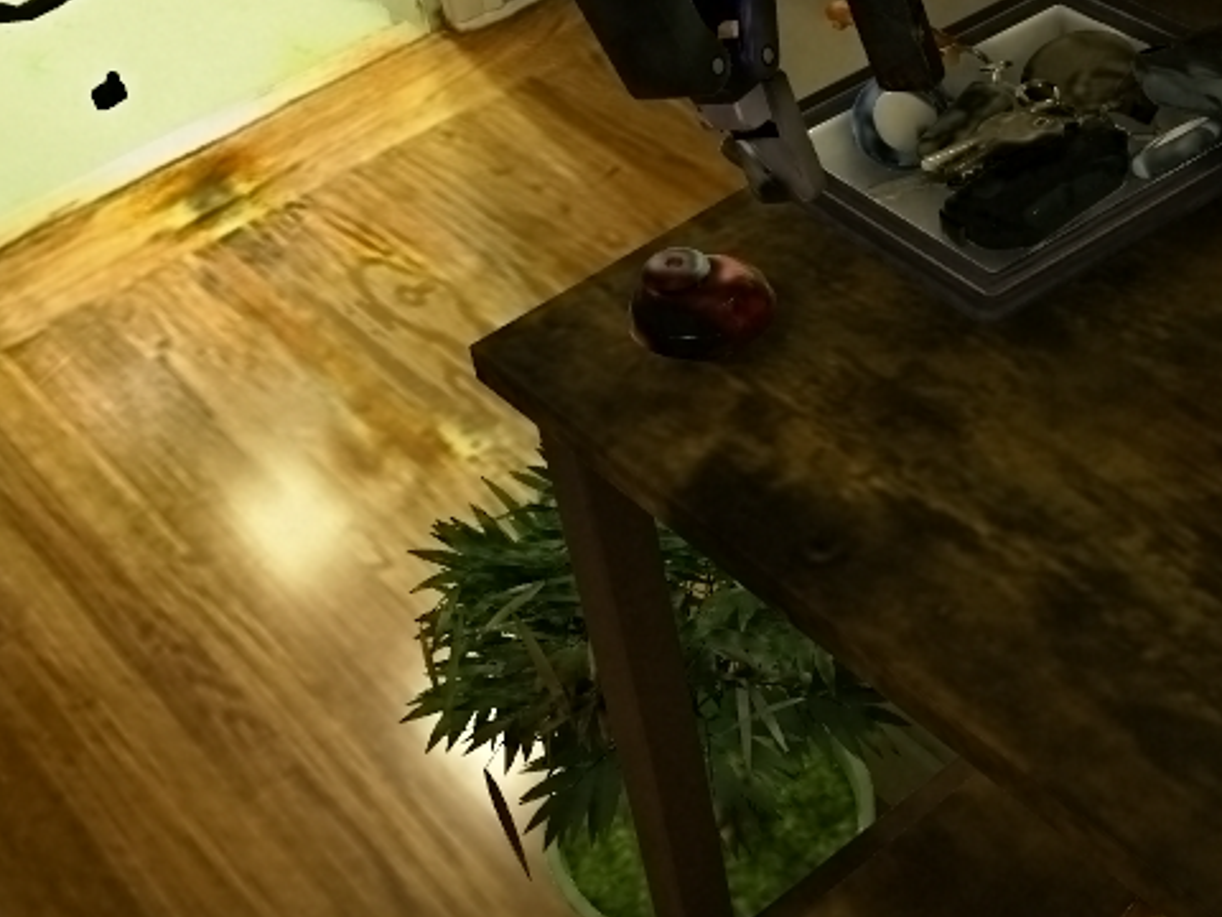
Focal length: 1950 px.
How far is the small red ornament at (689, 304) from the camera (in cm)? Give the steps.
Physical size ~ 4.5 cm
Edges: (634, 293), (771, 321)
Size in the image = sqrt((771 - 634)**2 + (321 - 293)**2) = 140 px
Depth = focal length * physical size / size in the image = 1950 * 4.5 / 140 = 62.7 cm
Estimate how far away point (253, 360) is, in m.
1.945
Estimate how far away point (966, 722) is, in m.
0.492
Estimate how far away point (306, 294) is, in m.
2.024
